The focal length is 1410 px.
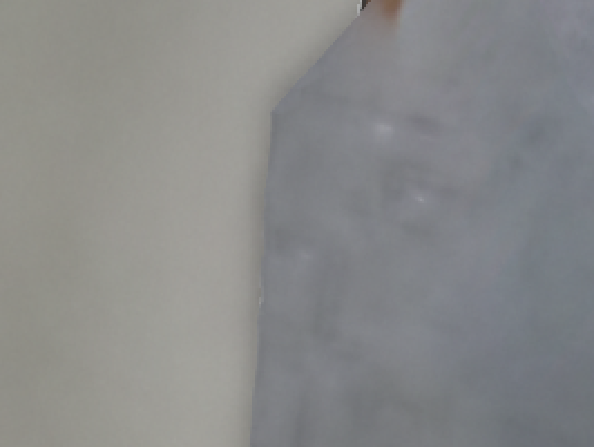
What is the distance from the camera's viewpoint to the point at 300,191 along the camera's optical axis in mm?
380

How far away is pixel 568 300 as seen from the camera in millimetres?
354

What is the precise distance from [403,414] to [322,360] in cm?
2.6

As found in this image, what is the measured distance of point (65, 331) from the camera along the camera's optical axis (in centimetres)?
42.4

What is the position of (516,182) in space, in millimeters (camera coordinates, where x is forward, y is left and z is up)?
(354, -56, 10)

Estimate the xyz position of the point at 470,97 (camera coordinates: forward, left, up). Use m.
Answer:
(0.355, -0.044, 0.032)

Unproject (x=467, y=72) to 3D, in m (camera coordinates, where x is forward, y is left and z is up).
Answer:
(0.353, -0.043, 0.038)

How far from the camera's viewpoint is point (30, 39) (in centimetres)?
41.0

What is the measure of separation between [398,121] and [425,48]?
0.02 metres

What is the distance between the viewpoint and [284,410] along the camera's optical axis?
1.291ft

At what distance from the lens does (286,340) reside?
1.276 ft

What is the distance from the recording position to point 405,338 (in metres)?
0.37

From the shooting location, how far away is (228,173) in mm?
391

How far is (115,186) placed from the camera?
0.41 meters
